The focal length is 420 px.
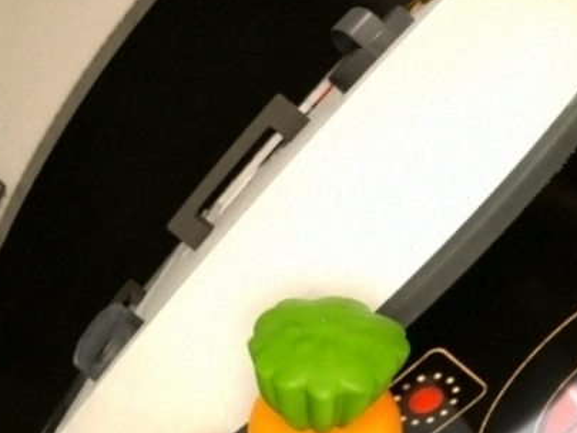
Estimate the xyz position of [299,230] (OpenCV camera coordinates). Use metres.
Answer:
(0.003, 0.003, 0.098)

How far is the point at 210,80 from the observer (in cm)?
61.4

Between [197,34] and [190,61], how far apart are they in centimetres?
4.4

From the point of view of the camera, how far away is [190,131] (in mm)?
638

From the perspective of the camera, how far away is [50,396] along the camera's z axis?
2.688 feet

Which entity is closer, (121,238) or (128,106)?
(128,106)

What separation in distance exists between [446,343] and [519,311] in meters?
0.023

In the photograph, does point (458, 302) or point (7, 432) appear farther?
point (7, 432)

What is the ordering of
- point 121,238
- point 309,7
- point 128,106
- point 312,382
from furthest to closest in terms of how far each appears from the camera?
1. point 121,238
2. point 128,106
3. point 309,7
4. point 312,382

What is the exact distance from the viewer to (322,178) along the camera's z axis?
0.094 m

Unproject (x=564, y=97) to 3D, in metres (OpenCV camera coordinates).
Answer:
(0.070, -0.031, 0.087)

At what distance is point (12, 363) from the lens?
2.607 ft

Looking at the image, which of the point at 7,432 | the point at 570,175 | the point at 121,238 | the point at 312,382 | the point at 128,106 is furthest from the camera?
the point at 7,432

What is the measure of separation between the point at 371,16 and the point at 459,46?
1.96 inches

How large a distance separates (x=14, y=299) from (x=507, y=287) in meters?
0.920

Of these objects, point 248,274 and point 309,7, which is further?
point 309,7

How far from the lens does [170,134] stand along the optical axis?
0.640 meters

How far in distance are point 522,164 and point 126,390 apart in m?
0.130

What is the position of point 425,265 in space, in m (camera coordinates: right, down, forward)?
(0.034, 0.012, 0.100)

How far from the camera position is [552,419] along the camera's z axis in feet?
0.378

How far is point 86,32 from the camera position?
19.6 centimetres

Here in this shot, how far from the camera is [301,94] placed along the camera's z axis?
62.0 centimetres

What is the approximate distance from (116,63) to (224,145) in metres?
0.229
